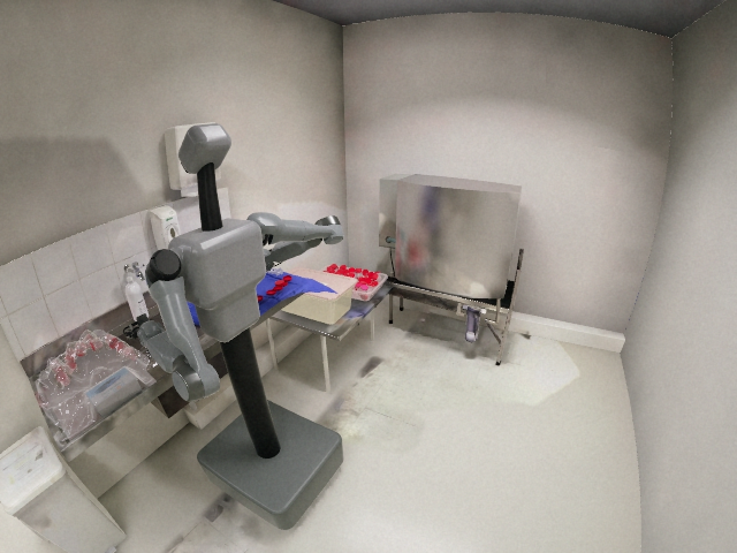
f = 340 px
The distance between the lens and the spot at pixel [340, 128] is 2.8 m.
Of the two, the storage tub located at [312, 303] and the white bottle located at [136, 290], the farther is the storage tub.
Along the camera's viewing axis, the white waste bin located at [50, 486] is 0.7 m out.
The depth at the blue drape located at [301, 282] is 1.8 m.
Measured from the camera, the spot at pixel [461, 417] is 2.0 m away.
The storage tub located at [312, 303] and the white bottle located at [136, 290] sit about 1.0 m from each other.
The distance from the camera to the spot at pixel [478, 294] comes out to 2.3 m.
